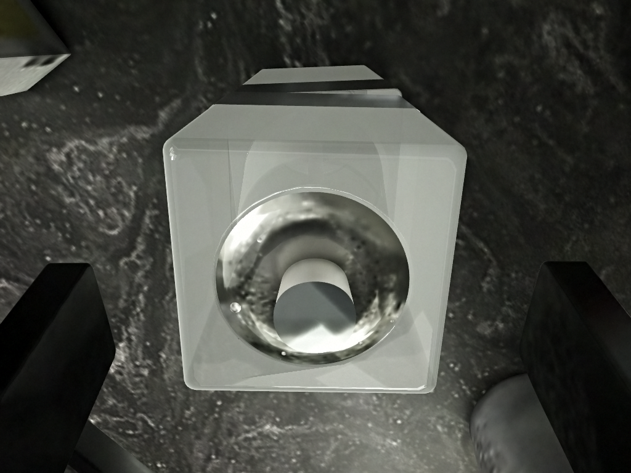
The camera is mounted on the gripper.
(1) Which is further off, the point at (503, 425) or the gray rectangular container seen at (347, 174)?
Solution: point at (503, 425)
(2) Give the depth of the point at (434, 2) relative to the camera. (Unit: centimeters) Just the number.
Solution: 20.5
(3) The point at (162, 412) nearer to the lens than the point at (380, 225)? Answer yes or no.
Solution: no
